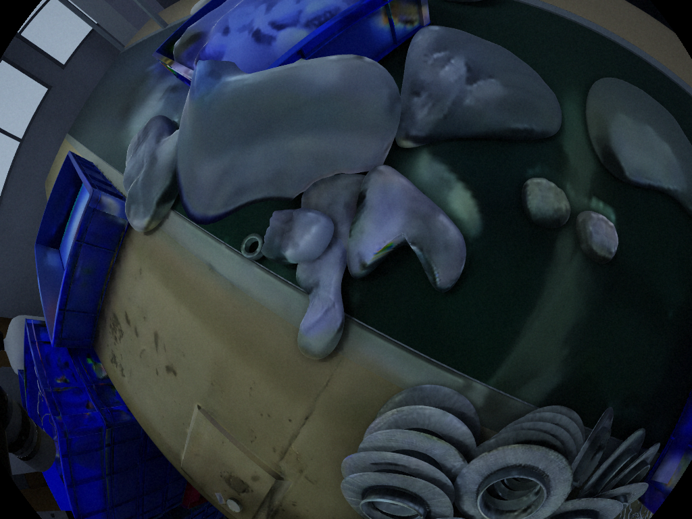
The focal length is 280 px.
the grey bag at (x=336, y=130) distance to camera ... 272 millimeters
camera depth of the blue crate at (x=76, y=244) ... 376 millimeters
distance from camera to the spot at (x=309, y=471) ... 283 millimeters
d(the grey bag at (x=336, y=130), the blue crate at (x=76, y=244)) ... 570 millimeters
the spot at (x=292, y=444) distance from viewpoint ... 297 millimeters
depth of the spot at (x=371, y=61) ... 248 millimeters
